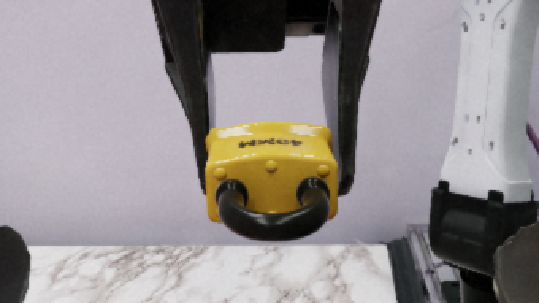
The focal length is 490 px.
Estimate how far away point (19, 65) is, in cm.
85.2
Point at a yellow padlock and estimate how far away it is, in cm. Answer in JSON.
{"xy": [263, 170], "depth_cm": 15.9}
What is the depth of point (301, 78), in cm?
76.7
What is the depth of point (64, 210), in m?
0.869
